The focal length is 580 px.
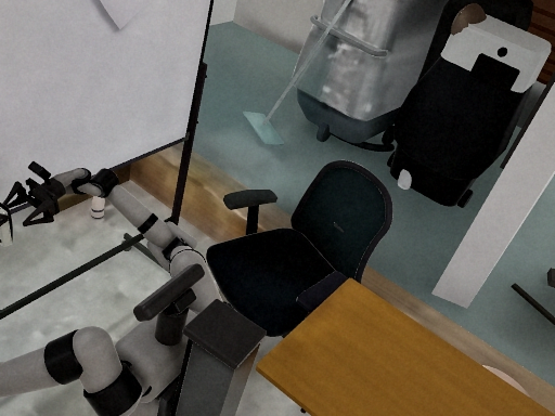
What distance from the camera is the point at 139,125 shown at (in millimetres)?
2051

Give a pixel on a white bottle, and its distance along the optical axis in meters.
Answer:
(100, 210), 3.032 meters

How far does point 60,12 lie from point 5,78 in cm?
22.5

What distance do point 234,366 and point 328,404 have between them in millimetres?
654

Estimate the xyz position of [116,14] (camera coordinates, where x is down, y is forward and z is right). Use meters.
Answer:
(-0.566, 1.687, -0.471)

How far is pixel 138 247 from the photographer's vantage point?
2.859 m

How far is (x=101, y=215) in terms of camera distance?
10.031 ft

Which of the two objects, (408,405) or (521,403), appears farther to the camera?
(521,403)

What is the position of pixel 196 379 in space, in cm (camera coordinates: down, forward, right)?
(34.1, 114.5, -16.0)

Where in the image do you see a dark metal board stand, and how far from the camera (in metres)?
[129, 243], 2.415 metres

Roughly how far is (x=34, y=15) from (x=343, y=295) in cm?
126.4

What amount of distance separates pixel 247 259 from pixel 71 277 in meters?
0.700

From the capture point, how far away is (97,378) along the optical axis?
1.075 metres

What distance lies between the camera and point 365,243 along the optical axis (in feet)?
7.636

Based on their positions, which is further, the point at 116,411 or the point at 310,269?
the point at 310,269

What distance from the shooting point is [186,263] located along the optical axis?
4.299ft

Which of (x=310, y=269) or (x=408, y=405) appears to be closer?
(x=408, y=405)

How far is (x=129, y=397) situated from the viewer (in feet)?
3.616

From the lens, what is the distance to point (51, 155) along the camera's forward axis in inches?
70.17
